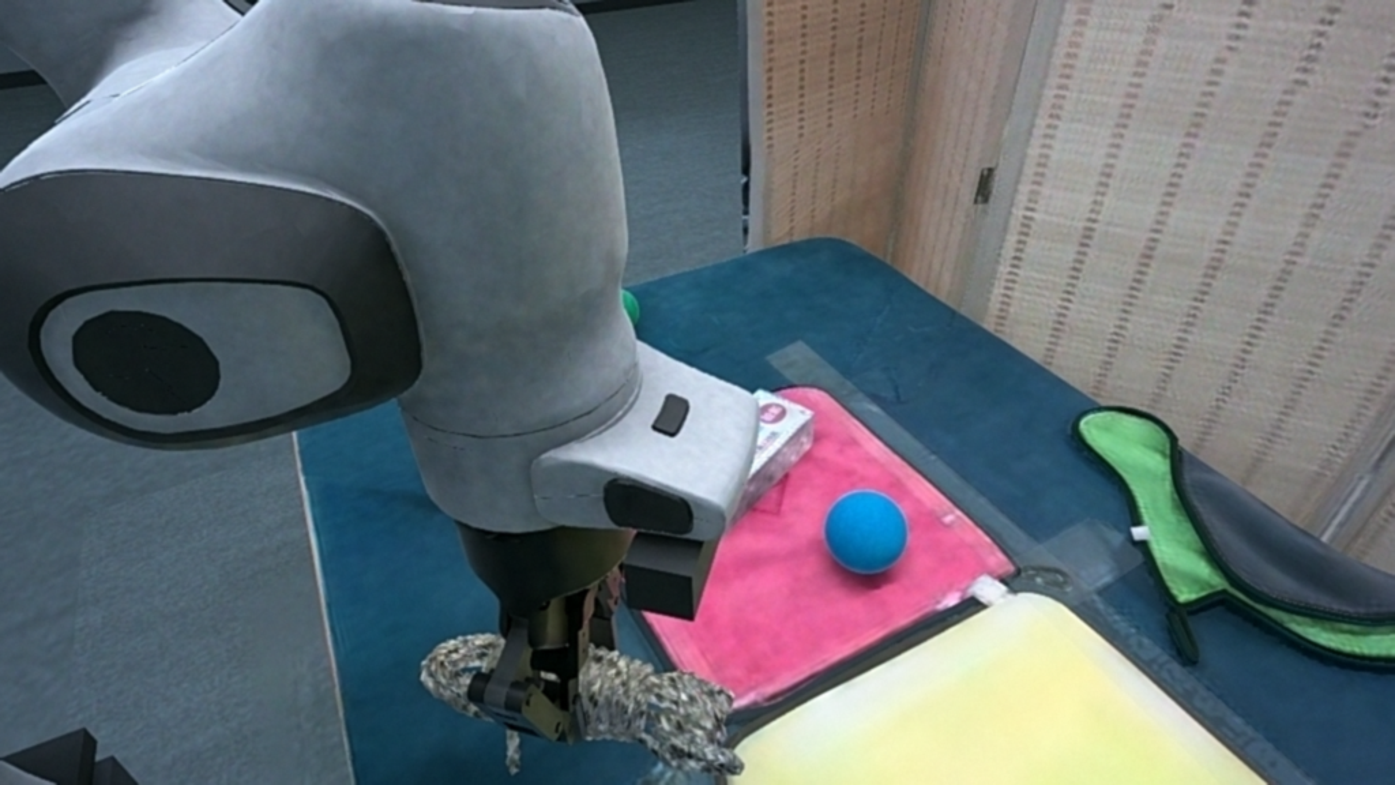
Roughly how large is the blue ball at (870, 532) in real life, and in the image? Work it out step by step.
Actual size ≈ 6.1 cm
Endpoints: (824, 532), (908, 532)
Size in pixels = 908 − 824 = 84 px
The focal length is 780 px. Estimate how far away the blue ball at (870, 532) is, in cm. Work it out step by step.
Distance = focal length × actual size ÷ size in pixels = 780 × 6.1 ÷ 84 = 56.6 cm
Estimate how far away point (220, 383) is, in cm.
20.3
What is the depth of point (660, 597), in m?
0.275
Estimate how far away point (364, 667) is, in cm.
54.3
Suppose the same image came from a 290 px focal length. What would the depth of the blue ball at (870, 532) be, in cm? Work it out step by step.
Distance = focal length × actual size ÷ size in pixels = 290 × 6.1 ÷ 84 = 21.1 cm
